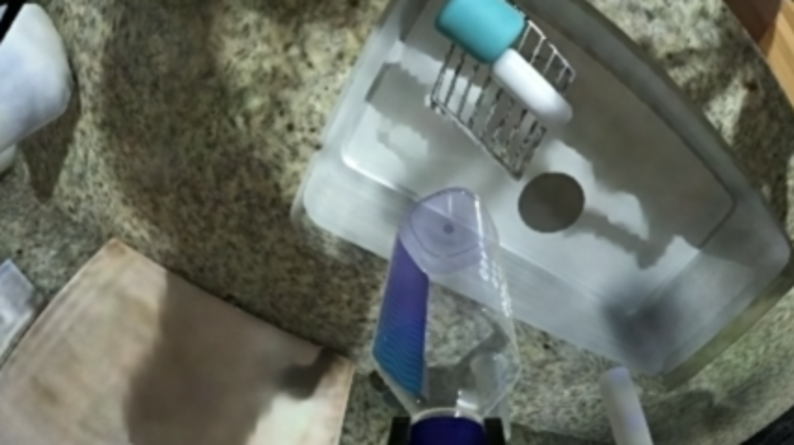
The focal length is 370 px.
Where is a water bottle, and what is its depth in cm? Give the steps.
Location: (453, 272)
Opposite edges: (376, 322), (508, 298)
Span in pixels = √((508 - 376)² + (322 - 298)²) = 134 px
Real span ≈ 6.6 cm
Depth = focal length · real span / span in pixels = 370 · 6.6 / 134 = 18.2 cm
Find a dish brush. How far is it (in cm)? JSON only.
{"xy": [481, 38], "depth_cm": 23.1}
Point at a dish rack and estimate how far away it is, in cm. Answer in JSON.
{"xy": [513, 174], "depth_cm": 34.6}
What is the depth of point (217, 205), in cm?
32.7
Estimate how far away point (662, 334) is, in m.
0.617
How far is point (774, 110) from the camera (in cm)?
25.4
